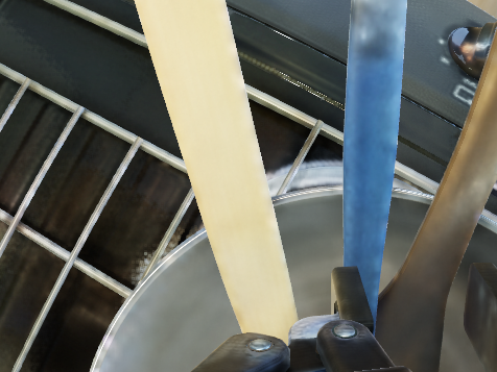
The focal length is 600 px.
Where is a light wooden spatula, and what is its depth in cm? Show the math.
Pixel: (245, 216)
Edges: (169, 115), (247, 96)
Span in the image = sqrt((247 - 169)^2 + (115 - 96)^2) = 80 px
True span: about 2.5 cm
Distance from the camera = focal length * true span / span in the image = 600 * 2.5 / 80 = 18.8 cm
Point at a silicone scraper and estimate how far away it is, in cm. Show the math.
Pixel: (365, 192)
Edges: (343, 133), (397, 136)
Span in the image = sqrt((397 - 343)^2 + (136 - 133)^2) = 54 px
True span: about 1.7 cm
Distance from the camera = focal length * true span / span in the image = 600 * 1.7 / 54 = 18.9 cm
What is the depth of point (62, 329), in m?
0.33
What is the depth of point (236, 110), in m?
0.18
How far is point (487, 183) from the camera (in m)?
0.19
